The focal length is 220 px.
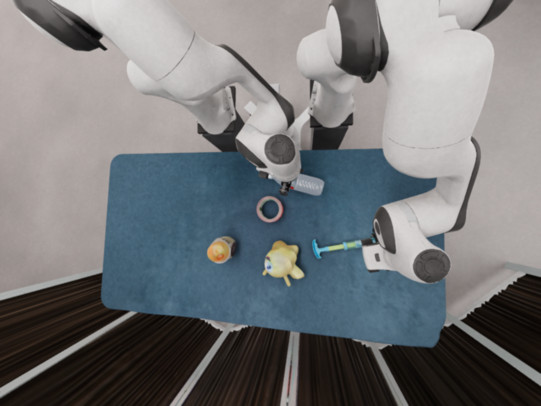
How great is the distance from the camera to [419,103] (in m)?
0.259

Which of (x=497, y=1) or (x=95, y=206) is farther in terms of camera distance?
(x=95, y=206)

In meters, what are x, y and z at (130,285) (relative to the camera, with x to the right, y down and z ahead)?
(-0.642, 0.380, 1.004)

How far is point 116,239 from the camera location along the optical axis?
103.1cm

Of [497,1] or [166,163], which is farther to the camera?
[166,163]

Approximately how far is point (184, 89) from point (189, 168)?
0.657 metres

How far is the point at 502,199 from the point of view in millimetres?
1421

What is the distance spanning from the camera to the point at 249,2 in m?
1.794

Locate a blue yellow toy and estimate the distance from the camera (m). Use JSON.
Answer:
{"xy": [356, 242], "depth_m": 0.837}

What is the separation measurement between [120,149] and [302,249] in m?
1.869

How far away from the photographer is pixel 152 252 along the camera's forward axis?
998 millimetres

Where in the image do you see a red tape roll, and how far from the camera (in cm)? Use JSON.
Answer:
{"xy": [260, 204], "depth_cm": 88.8}

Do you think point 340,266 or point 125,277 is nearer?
point 340,266

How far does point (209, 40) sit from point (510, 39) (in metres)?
2.176

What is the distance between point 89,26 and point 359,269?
3.169 feet

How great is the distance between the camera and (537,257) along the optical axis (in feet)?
4.497

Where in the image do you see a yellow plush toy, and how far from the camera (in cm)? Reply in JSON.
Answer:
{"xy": [281, 257], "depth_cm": 81.1}

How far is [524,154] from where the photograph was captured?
141.8 centimetres

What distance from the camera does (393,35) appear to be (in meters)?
0.255

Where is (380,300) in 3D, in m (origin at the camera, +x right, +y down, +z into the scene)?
(0.422, 0.371, 0.837)
